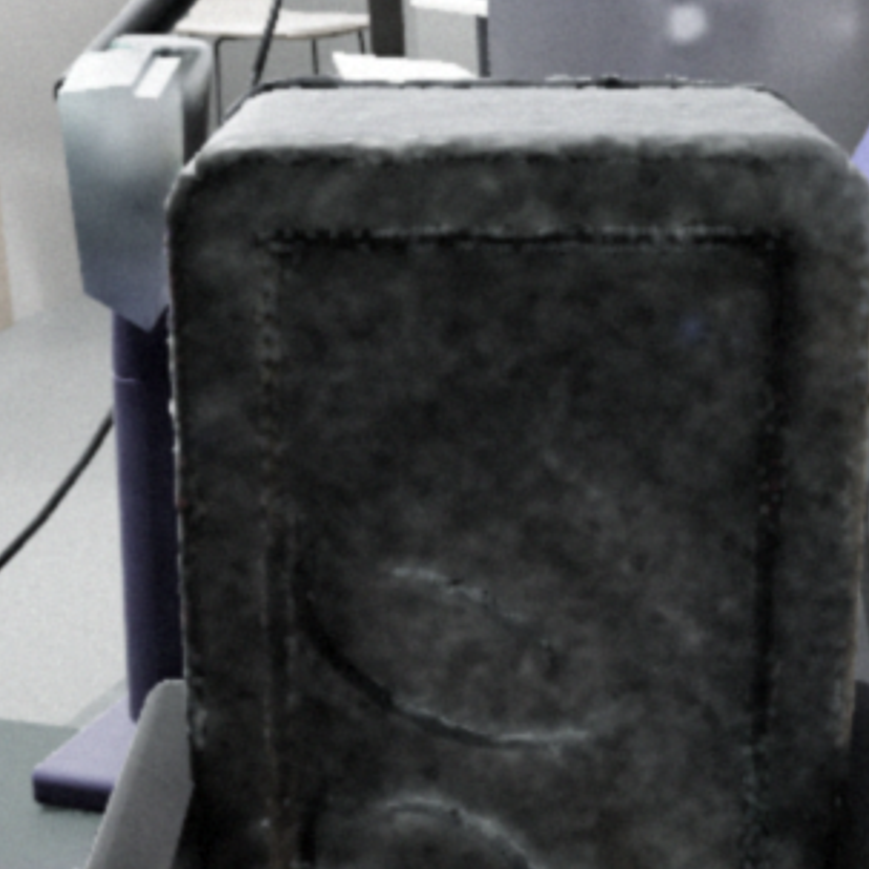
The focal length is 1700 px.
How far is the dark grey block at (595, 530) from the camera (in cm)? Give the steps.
Real size ≈ 4.9 cm
Edge pixels: (178, 530), (862, 530)
Size in the image = 862 - 178 = 684 px
Distance = focal length * real size / size in the image = 1700 * 4.9 / 684 = 12.2 cm
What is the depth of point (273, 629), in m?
0.13
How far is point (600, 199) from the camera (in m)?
0.12
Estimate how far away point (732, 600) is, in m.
0.13
